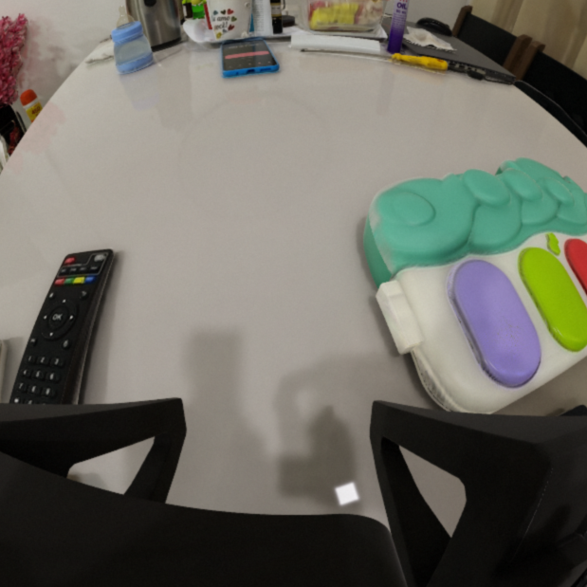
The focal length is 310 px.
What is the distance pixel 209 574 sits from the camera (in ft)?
0.052

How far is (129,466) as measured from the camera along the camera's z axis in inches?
5.28

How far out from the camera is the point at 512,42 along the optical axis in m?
0.610

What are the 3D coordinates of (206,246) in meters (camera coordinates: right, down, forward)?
(-0.059, -0.032, 0.205)

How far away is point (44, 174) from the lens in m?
0.265

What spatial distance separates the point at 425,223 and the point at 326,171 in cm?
11.0

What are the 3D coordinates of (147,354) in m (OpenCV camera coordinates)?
(-0.085, 0.035, 0.166)

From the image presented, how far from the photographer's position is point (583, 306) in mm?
145

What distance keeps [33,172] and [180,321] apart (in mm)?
315

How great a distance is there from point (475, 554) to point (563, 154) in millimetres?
516

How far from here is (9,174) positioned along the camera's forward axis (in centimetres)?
27.8

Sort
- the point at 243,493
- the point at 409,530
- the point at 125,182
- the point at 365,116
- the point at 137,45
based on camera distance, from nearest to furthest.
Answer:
the point at 409,530 → the point at 243,493 → the point at 125,182 → the point at 365,116 → the point at 137,45

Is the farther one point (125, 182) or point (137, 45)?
point (137, 45)

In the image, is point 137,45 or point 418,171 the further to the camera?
point 137,45

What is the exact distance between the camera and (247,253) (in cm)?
20.1

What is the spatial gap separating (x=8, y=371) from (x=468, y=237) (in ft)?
1.069

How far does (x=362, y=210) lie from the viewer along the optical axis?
0.728 ft
